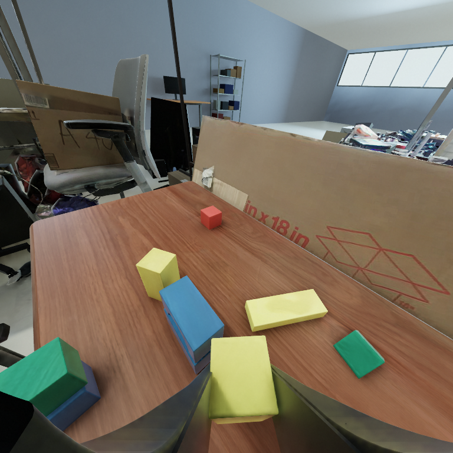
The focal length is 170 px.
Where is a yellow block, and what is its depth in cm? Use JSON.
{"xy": [235, 367], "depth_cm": 8.0}
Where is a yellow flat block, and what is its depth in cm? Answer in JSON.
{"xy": [262, 315], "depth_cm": 18.7}
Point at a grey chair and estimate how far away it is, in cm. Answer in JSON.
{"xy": [133, 100], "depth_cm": 103.6}
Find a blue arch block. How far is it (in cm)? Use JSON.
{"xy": [181, 310], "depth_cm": 14.3}
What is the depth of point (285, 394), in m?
0.064
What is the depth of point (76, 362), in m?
0.126
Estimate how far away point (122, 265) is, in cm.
24.5
